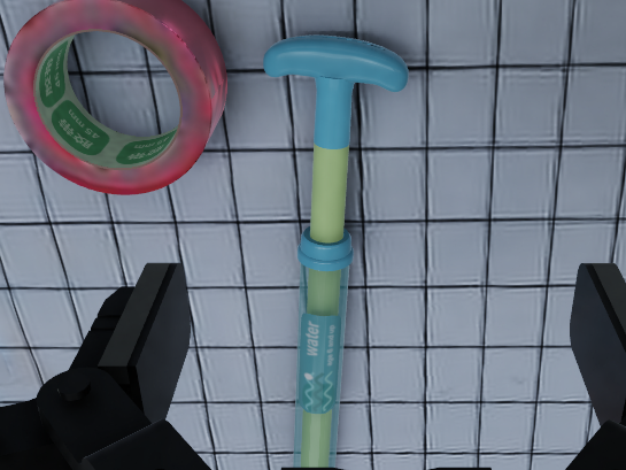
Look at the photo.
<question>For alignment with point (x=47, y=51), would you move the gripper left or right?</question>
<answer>left</answer>
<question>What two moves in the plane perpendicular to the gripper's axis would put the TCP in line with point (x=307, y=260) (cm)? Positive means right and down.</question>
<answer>(-3.9, 14.7)</answer>
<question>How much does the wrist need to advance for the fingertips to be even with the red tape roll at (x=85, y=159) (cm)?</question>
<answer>24.1</answer>
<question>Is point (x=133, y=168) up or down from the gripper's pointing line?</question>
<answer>down</answer>
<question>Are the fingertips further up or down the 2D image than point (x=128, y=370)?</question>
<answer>up</answer>
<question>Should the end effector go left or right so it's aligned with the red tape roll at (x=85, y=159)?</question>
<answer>left</answer>
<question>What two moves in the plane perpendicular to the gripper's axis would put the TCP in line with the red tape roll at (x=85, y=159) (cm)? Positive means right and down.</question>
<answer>(-15.6, 7.6)</answer>
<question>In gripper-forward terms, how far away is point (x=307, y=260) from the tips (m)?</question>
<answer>0.251</answer>
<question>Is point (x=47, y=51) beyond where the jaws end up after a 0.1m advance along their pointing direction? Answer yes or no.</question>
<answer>yes</answer>
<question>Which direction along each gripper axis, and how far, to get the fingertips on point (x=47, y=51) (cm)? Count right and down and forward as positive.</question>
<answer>(-16.4, 1.6, 24.0)</answer>
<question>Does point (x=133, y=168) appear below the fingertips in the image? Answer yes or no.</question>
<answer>no</answer>
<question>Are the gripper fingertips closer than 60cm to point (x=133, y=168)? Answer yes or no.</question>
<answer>yes</answer>
